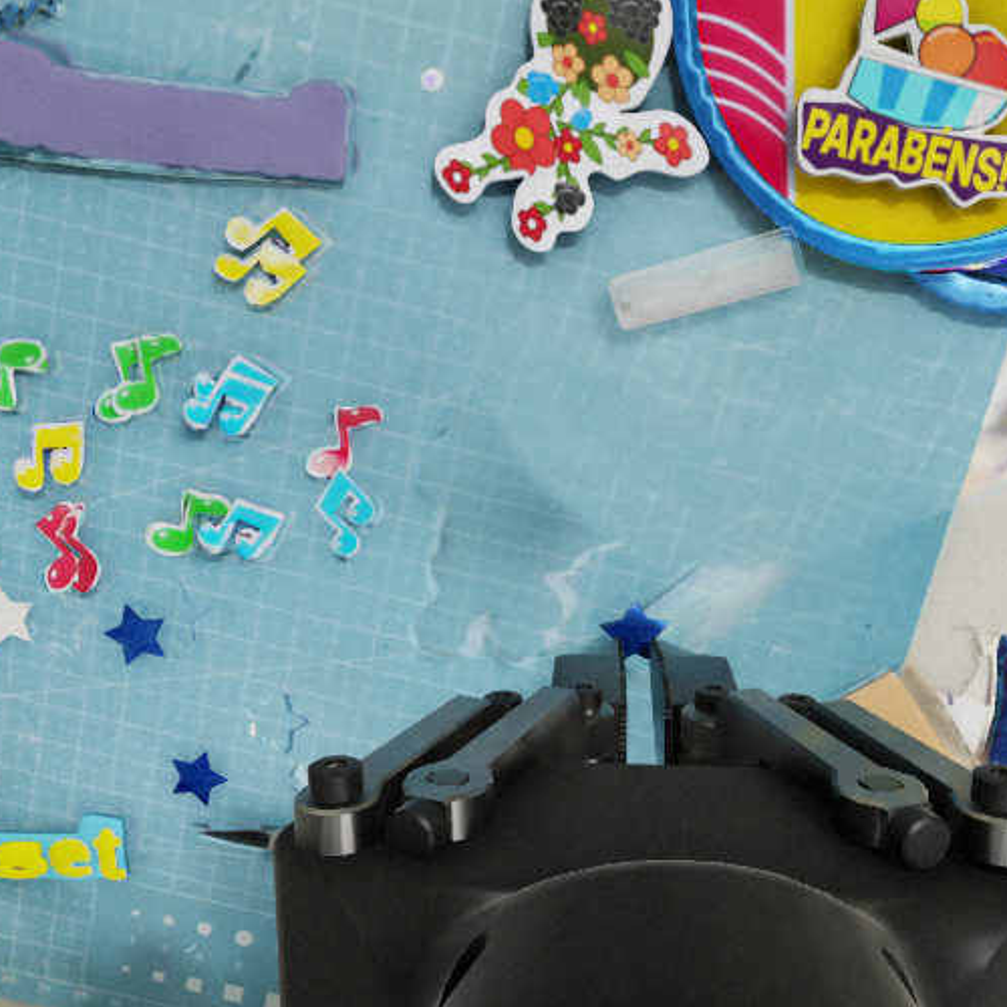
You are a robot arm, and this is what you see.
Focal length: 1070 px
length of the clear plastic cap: 0.042 meters
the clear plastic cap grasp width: 0.013 meters
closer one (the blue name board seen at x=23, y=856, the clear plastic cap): the clear plastic cap
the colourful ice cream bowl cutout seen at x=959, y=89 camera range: 0.225 meters
